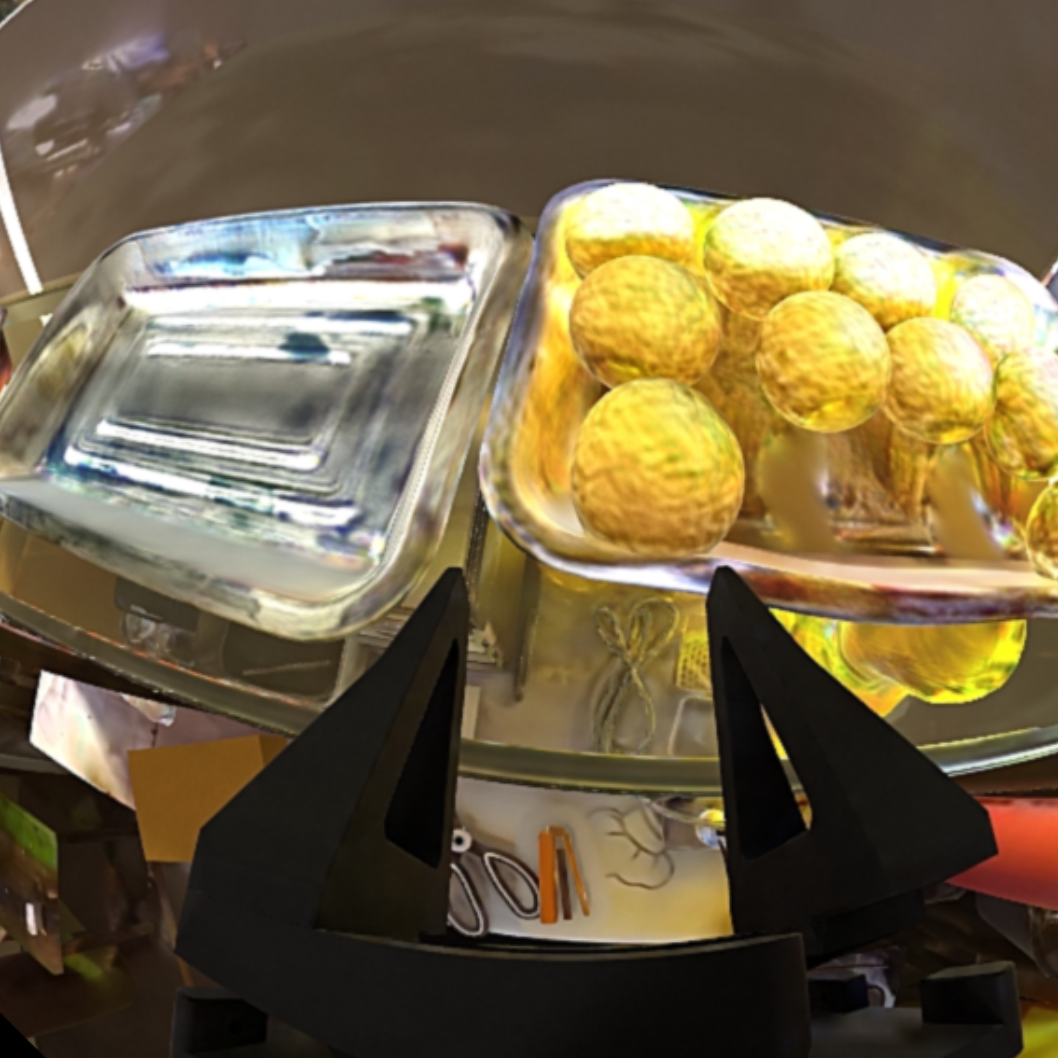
- I'm wondering whether the golden-yellow ball @ column 685, row 486 is less wide than 30mm.
- no
- checking depth order, the golden-yellow ball @ column 685, row 486 or the empty tray @ column 170, row 445 nearer the camera?
- the golden-yellow ball
- Depth to the scissors @ column 459, row 844, please.
- approx. 420mm
